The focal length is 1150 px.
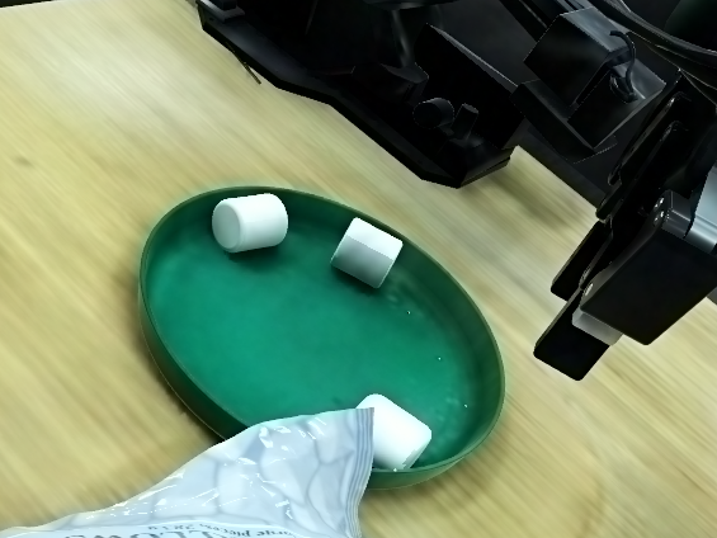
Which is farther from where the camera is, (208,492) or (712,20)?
(208,492)

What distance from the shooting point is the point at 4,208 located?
1.771ft

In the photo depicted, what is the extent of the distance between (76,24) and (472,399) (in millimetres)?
329

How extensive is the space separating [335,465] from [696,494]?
0.237 meters

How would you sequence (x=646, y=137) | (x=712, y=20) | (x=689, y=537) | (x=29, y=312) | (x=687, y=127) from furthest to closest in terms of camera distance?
(x=689, y=537), (x=29, y=312), (x=646, y=137), (x=687, y=127), (x=712, y=20)

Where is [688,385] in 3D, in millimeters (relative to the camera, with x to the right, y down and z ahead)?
(188, 66, 667)

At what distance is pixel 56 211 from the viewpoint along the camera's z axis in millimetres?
554

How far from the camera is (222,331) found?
0.534 metres

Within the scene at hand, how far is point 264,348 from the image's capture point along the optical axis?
538mm

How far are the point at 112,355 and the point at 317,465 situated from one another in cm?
11.5

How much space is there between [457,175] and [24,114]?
0.264m

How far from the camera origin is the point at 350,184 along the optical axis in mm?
678

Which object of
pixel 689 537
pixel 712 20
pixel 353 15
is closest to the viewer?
pixel 712 20

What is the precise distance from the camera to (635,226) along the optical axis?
0.408 metres

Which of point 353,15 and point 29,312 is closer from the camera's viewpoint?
point 29,312

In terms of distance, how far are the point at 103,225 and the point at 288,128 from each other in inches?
6.72

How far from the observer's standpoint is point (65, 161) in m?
0.585

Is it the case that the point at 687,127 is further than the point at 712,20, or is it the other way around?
the point at 687,127

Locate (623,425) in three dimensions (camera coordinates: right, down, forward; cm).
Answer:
(13.9, 8.2, 61.3)

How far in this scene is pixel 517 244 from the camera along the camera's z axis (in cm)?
70.4

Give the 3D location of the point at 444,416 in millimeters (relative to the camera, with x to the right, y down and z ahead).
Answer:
(41, 71, 554)

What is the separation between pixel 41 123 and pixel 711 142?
0.362m

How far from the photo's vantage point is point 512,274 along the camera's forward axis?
67.7 centimetres
